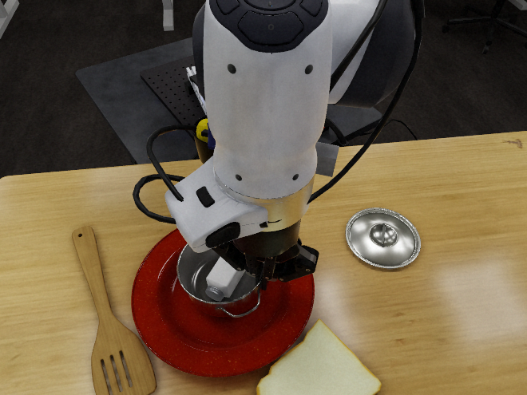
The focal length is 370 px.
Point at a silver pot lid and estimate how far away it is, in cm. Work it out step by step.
Pixel: (374, 231)
Opposite edges: (348, 221), (417, 255)
Span in pixels = √((417 − 348)² + (255 − 221)²) = 77 px
Physical span ≈ 12.1 cm
Depth = focal length × physical span / span in pixels = 370 × 12.1 / 77 = 58.1 cm
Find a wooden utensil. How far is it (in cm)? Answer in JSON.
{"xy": [114, 341], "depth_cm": 48.6}
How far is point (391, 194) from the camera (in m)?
0.665
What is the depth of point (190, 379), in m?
0.468
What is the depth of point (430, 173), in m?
0.699
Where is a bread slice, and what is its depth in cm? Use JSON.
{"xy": [326, 375], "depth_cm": 45.6}
